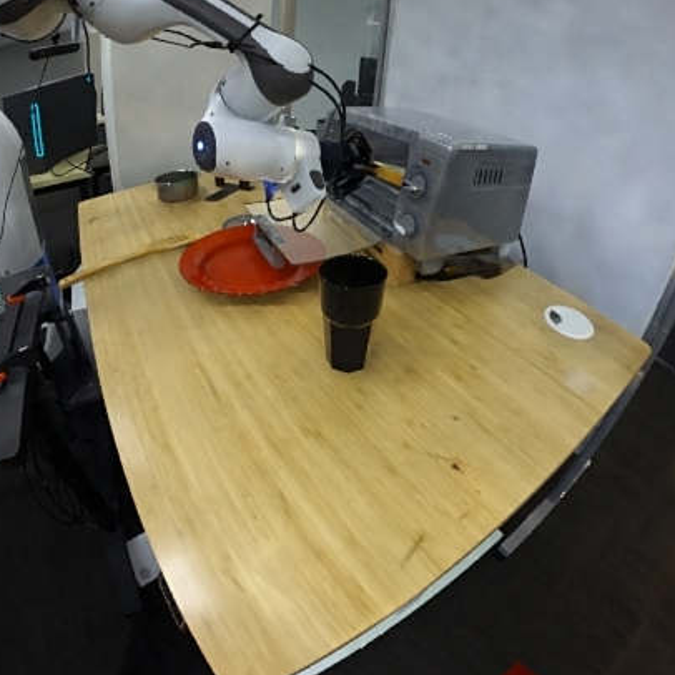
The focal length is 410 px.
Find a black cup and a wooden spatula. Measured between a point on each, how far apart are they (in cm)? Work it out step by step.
Black cup: at (349, 339), depth ≈ 45.9 cm
Wooden spatula: at (160, 245), depth ≈ 72.1 cm
Gap across the image ≈ 41.3 cm
Depth gap = 72.1 − 45.9 = 26.2 cm
Distance = √(gap across the image² + depth gap²) = √(41.3² + 26.2²) = 48.9 cm
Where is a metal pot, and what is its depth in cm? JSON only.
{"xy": [172, 188], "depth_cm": 90.3}
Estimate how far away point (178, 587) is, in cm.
26.7
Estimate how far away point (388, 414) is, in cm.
44.8
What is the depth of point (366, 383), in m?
0.486
